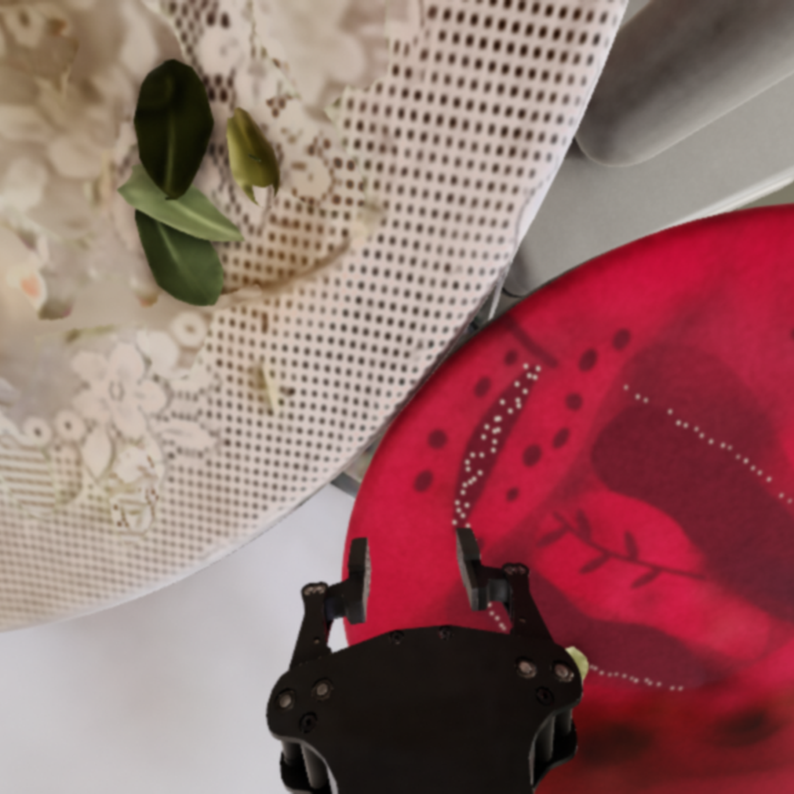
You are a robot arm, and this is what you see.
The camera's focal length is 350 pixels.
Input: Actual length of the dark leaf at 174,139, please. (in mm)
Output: The physical length of the dark leaf at 174,139 comes to roughly 62mm.
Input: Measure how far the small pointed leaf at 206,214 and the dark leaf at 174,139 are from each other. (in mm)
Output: distance from the small pointed leaf at 206,214 to the dark leaf at 174,139 is roughly 34mm
